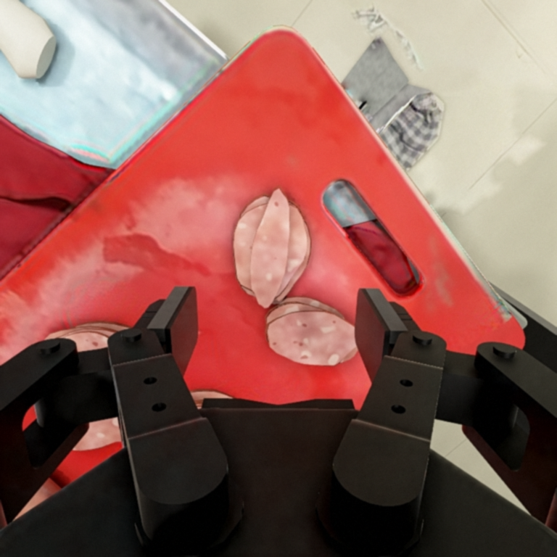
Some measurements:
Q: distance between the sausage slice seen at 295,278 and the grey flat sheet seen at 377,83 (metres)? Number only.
0.952
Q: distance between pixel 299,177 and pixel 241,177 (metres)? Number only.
0.034
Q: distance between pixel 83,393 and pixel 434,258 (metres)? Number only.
0.219
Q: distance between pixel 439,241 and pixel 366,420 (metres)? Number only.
0.210
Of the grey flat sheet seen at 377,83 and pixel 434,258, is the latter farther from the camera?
No.
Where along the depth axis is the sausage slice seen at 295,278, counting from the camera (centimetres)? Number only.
25.8
